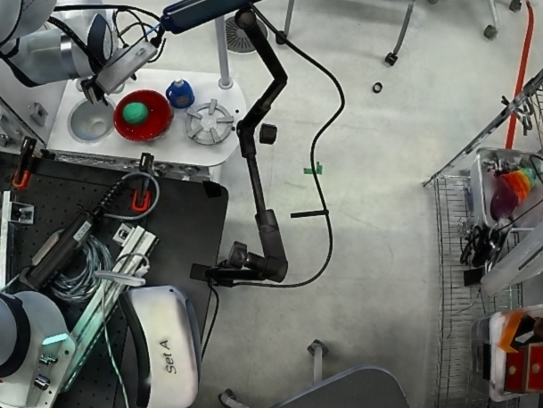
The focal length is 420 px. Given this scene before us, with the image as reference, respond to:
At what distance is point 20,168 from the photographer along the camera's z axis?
2.332 ft

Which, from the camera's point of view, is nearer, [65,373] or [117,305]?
[65,373]

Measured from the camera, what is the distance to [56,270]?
0.646m

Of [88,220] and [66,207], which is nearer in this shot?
[88,220]

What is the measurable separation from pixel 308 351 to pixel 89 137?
998 millimetres

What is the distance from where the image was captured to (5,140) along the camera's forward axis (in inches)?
43.48

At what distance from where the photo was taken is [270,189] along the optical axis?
1.558 m

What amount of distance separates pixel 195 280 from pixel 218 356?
0.770 m

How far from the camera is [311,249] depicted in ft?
4.941

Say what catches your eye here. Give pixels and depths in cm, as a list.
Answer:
- red bowl (148, 127): 109.6 cm
- white headset (165, 353): 56.3 cm

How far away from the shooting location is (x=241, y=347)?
139.0cm

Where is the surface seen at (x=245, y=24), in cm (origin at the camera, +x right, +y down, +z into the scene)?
(-2.4, -18.4, 40.0)

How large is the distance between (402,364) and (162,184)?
113.7cm

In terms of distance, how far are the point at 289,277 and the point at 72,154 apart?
2.753ft

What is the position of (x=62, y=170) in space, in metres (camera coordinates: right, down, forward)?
(-0.414, -0.061, 0.754)

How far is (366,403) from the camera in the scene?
2.896ft

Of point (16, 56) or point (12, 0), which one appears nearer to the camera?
point (12, 0)

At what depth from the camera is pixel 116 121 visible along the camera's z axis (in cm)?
104.5
